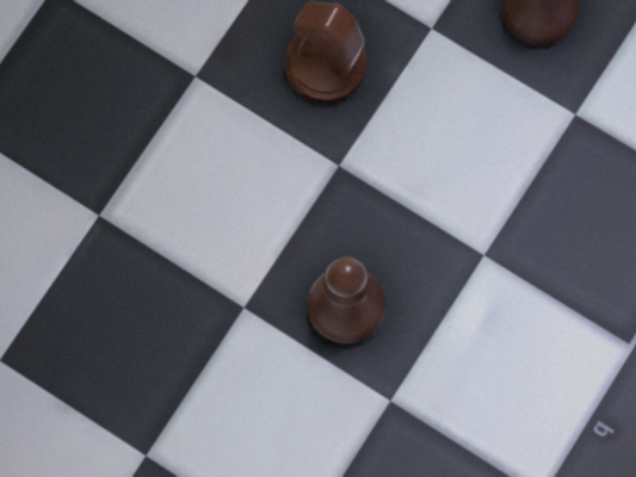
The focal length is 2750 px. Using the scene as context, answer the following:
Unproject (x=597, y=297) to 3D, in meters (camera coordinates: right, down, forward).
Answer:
(0.057, 0.012, 0.562)

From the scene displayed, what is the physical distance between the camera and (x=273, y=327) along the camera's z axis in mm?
561

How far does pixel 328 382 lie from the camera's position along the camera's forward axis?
1.828 ft

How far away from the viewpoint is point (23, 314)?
1.848 ft

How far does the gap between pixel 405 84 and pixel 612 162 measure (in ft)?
0.152

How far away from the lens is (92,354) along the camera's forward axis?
0.560m

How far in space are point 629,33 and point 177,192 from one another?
0.101 m

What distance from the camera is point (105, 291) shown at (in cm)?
56.4

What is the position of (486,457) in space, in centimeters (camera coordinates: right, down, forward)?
(3.4, 4.4, 55.2)

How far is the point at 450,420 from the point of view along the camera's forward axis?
21.82 inches

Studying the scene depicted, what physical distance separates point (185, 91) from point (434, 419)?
0.088 m

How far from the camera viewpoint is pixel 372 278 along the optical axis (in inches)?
21.95

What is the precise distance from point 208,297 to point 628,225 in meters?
0.088

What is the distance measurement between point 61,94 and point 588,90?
11.1 cm

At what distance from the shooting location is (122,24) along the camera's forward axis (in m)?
0.583

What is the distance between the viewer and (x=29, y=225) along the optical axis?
569mm

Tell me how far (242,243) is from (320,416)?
0.040 metres

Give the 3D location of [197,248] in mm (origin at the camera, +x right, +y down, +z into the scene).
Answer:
(-25, 2, 567)
